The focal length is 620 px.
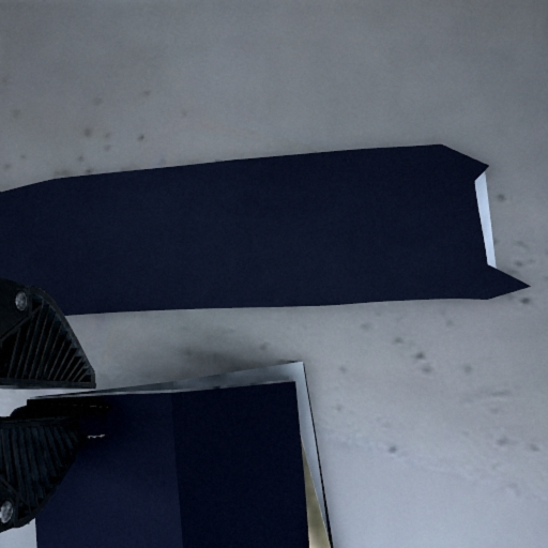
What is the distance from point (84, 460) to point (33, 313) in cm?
5.6

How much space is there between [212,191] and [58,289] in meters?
0.071

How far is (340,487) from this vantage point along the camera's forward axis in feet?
0.708

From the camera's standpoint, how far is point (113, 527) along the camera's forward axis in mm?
181

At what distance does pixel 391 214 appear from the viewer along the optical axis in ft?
0.750

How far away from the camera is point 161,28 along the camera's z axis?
0.850 feet

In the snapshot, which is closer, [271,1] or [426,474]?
[426,474]

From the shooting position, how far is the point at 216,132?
9.73 inches

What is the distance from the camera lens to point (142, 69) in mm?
257

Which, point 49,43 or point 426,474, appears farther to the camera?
point 49,43

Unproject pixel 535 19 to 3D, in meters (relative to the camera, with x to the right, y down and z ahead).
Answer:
(0.100, -0.097, 0.238)

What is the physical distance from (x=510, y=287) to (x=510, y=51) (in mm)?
92

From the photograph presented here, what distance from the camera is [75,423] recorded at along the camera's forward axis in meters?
0.174

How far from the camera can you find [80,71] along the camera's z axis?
260 mm

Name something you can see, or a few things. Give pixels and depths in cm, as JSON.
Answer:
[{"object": "dark navy strip", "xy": [399, 233], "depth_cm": 22.7}]

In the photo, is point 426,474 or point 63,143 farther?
point 63,143

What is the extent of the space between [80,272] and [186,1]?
0.121 m

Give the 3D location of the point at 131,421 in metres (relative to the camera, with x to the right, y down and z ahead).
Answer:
(-0.042, 0.043, 0.182)
